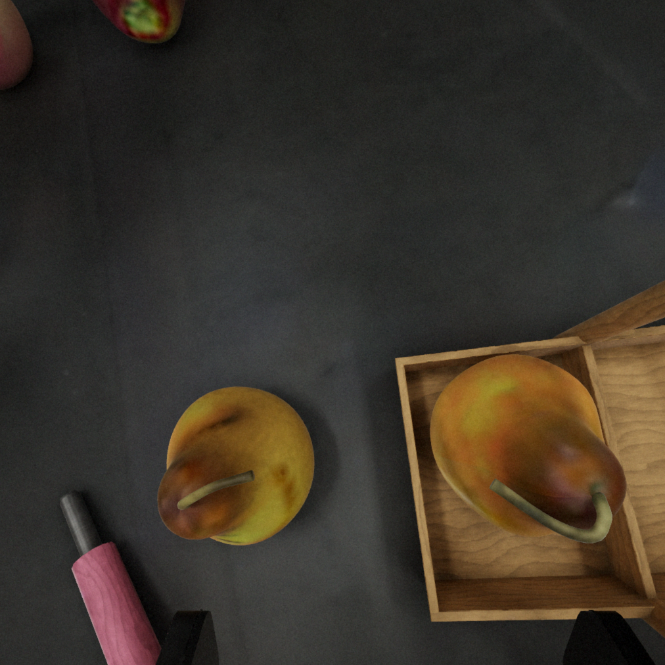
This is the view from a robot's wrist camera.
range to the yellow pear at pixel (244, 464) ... 160 mm
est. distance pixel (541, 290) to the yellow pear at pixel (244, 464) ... 188 mm
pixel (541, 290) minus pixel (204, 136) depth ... -67 mm
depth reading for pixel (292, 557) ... 212 mm
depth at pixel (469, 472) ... 152 mm
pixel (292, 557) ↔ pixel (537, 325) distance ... 192 mm
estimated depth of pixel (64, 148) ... 309 mm
